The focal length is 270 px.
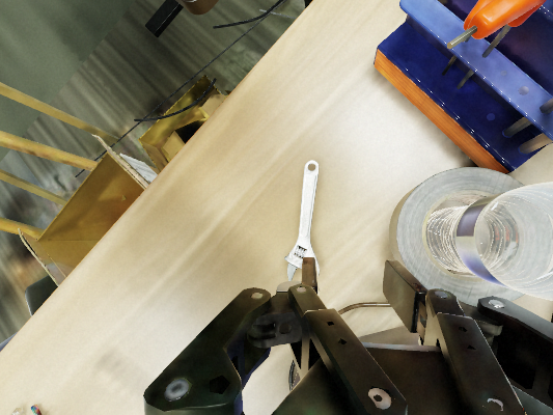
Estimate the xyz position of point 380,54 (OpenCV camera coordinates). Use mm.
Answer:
(116, -170, 299)

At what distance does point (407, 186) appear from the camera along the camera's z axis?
30.6 cm

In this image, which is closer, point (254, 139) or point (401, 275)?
point (401, 275)

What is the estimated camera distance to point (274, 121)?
353 millimetres

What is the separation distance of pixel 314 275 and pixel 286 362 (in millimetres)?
237

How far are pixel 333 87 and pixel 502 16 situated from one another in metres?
0.196

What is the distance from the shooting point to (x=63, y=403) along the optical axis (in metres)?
0.387

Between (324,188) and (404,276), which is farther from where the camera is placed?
(324,188)

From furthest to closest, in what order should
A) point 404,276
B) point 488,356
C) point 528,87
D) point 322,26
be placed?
point 322,26 → point 528,87 → point 404,276 → point 488,356

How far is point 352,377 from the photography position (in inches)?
2.60

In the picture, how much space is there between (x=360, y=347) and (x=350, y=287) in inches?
9.74

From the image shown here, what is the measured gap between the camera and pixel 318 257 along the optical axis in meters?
0.322

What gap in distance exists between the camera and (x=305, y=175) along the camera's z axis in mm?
330

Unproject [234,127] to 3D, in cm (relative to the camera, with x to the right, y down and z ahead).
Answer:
(-5.4, -10.8, 36.6)

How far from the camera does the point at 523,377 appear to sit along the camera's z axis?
0.097 m

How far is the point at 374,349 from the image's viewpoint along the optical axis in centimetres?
8.4

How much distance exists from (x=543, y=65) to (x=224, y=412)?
364 mm
